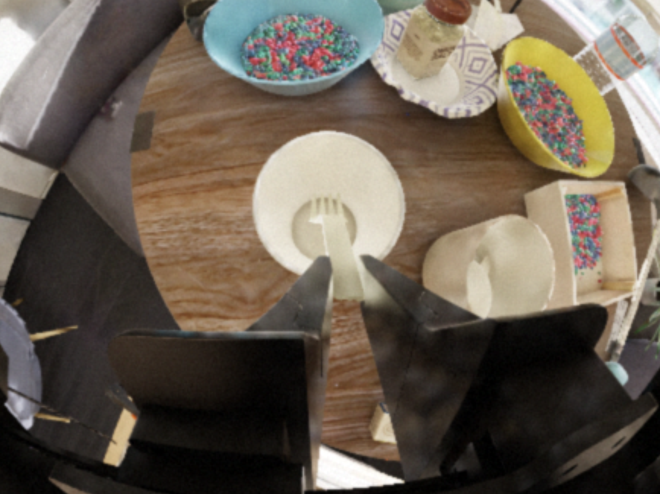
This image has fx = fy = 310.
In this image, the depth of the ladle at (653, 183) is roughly 26 cm.
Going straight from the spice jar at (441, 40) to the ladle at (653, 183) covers 36 cm.
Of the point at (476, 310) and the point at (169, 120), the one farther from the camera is the point at (169, 120).
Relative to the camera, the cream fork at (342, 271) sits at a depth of 11 cm.
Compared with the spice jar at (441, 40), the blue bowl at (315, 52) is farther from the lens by 4 cm.
